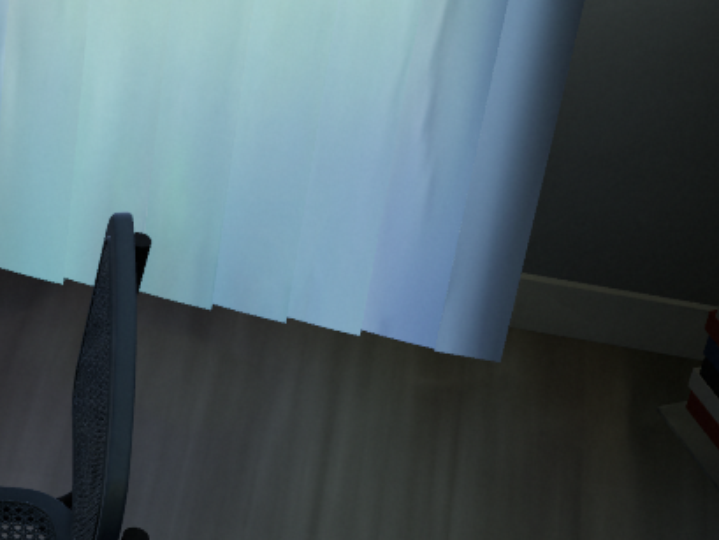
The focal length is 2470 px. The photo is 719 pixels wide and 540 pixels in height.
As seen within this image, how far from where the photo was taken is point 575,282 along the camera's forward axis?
146.30 inches

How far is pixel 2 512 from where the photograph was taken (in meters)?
2.660

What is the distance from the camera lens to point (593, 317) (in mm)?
3739

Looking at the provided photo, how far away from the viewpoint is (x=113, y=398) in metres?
2.240

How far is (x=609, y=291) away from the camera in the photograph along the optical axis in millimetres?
3711

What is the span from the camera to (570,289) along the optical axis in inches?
146.10

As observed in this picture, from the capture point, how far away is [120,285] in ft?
7.751

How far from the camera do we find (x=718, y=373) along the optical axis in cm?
357.0

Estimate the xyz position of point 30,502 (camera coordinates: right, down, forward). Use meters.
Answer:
(-0.358, 0.253, 2.679)

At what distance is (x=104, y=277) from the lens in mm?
2459

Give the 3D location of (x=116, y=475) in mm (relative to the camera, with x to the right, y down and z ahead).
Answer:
(-212, 180, 2153)

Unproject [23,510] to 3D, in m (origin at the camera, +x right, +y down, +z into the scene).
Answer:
(-0.363, 0.261, 2.666)
